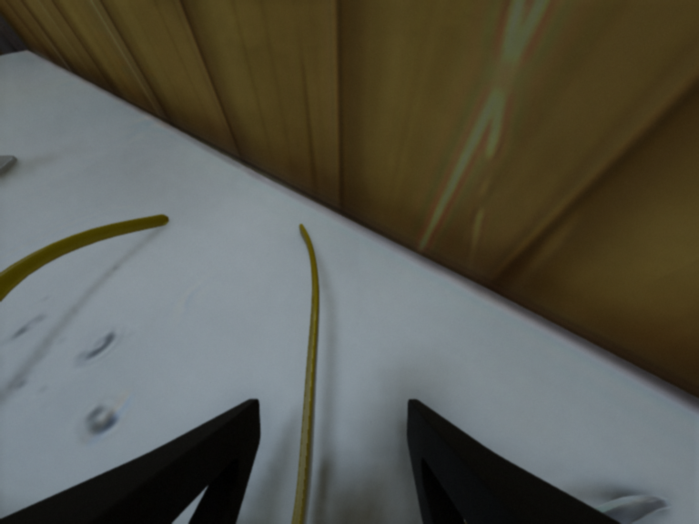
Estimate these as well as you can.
**What's the camera's distance to the spot at pixel (410, 307)?
A: 13.4 cm
B: 9.2 cm
C: 19.4 cm**
A: 13.4 cm

**What's the camera depth reading for the yellow glasses at (306, 476)?
A: 2.7 cm
B: 4.3 cm
C: 6.8 cm**
C: 6.8 cm

**depth of the spot at pixel (678, 486)
A: 9.2 cm
B: 19.9 cm**
A: 9.2 cm

**Roughly how much farther back than the spot at pixel (610, 40) is the spot at pixel (201, 91)?
A: 12.4 cm
B: 24.1 cm**
A: 12.4 cm

**What's the camera's distance to the spot at pixel (240, 101)?
A: 78.5 cm
B: 36.7 cm
C: 8.0 cm
D: 17.1 cm**
D: 17.1 cm

**Give me the depth of the spot at pixel (37, 325).
A: 26.7 cm
B: 12.6 cm
C: 2.8 cm
D: 6.0 cm**
B: 12.6 cm

**is the spot at pixel (209, 367) closer than 5 cm to the camera
A: Yes
B: No**
B: No

